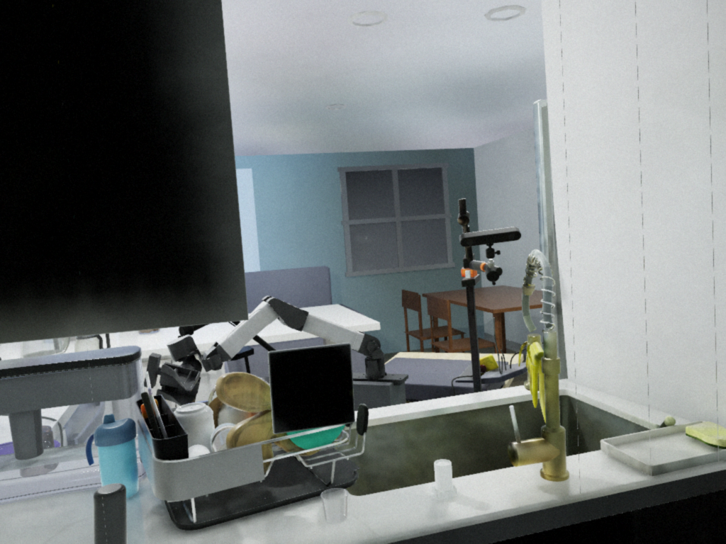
what depth is the blue sippy cup seen at x=113, y=435 at
Use a full sentence. Answer: The blue sippy cup seen at x=113, y=435 is at a depth of 109.5 centimeters.
Quick sanity check: the clear cup seen at x=339, y=498 more than 160 centimeters out from the camera? Reply YES or NO. Answer: NO
What's the distance to the surface at x=542, y=424 from the camera position? Use a full sentence. Answer: The estimated depth of the surface at x=542, y=424 from the camera is 161.6 centimeters.
